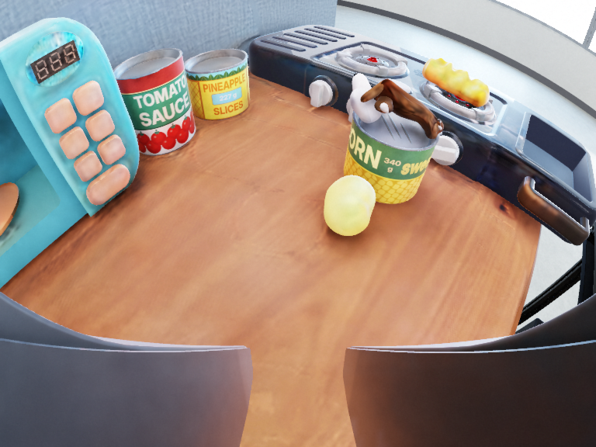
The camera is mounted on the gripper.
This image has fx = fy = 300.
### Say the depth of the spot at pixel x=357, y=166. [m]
0.218

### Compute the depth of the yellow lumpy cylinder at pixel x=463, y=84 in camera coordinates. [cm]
25.1

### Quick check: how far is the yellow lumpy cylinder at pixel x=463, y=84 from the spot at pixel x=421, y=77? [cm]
6.4

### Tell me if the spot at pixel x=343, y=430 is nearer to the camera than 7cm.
No.

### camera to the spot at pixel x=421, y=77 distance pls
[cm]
30.3

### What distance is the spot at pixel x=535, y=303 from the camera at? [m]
0.401

